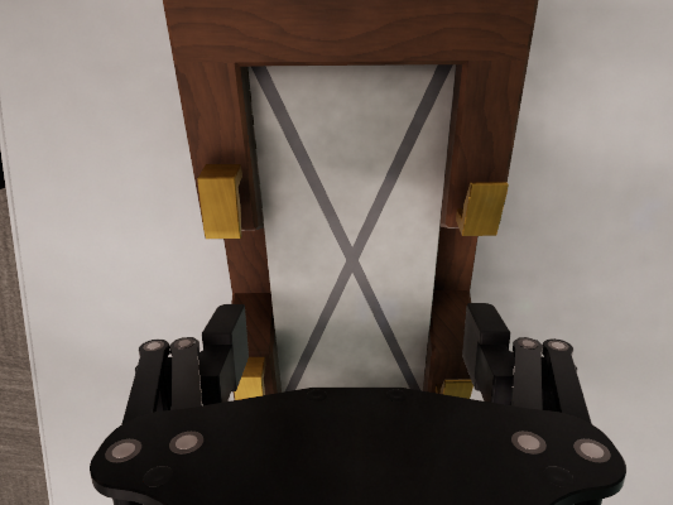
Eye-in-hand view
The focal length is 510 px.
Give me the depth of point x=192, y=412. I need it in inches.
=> Approx. 3.9 in
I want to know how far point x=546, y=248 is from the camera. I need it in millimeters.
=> Approx. 250 mm
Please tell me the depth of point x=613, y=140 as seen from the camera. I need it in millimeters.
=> Approx. 220 mm
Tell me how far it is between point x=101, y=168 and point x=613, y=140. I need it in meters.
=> Approx. 0.224 m
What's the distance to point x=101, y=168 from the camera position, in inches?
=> Approx. 9.1 in
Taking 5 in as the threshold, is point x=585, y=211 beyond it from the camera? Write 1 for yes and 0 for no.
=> 1
